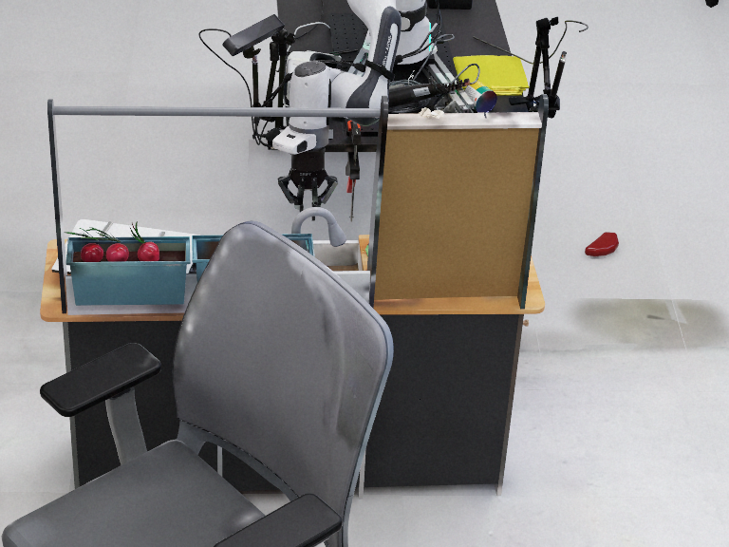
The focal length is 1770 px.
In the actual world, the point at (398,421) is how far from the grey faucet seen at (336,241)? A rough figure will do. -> Roughly 0.5 m.
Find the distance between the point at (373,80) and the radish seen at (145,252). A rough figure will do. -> It comes to 0.6 m.
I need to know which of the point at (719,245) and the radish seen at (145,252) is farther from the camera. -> The point at (719,245), by depth.
